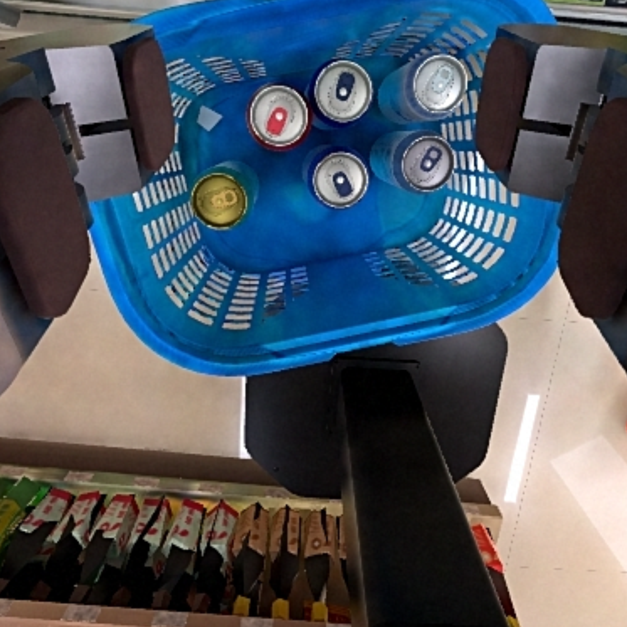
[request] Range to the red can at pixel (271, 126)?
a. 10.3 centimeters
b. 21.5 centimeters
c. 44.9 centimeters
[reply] c. 44.9 centimeters
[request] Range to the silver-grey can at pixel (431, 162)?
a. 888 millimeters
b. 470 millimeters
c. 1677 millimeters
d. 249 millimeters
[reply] b. 470 millimeters
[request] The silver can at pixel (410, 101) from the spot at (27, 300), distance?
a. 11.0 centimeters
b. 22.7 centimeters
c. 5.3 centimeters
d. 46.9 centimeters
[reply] d. 46.9 centimeters
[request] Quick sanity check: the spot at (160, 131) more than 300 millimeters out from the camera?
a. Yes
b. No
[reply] b. No
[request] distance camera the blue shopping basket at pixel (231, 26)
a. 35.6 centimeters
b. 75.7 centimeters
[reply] a. 35.6 centimeters
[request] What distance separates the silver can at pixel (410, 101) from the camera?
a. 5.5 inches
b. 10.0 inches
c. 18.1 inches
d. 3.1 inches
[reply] c. 18.1 inches
